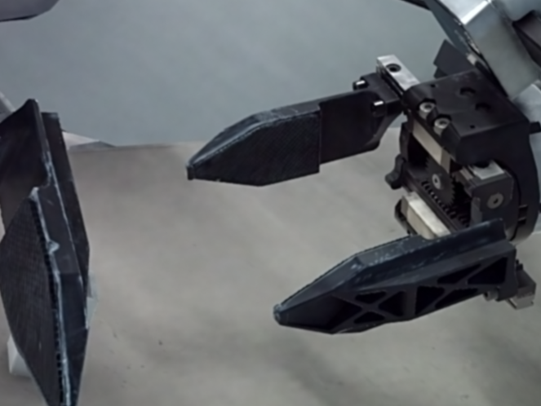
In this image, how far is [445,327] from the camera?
64.2 cm

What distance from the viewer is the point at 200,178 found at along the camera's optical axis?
0.544m

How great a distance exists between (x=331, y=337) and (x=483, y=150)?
0.388 ft

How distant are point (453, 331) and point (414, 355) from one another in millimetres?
33

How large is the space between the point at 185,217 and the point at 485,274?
164mm

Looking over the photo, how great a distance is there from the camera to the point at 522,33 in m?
0.483

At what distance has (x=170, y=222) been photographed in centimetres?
63.2

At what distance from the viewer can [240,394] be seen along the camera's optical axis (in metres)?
0.548

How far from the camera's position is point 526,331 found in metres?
0.665

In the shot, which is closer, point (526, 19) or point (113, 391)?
point (526, 19)

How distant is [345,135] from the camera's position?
570mm

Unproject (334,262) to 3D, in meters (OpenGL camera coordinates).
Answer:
(0.027, -0.025, -0.654)

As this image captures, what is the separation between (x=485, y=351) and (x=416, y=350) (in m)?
0.035

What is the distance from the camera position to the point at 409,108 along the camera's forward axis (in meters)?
0.542

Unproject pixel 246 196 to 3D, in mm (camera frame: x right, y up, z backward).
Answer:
(-11, 3, -675)

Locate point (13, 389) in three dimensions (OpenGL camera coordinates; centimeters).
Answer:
(-8.2, -6.0, -50.4)

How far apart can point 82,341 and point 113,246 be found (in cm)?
25.3

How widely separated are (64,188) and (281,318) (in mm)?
138

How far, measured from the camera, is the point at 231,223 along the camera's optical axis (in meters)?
0.650
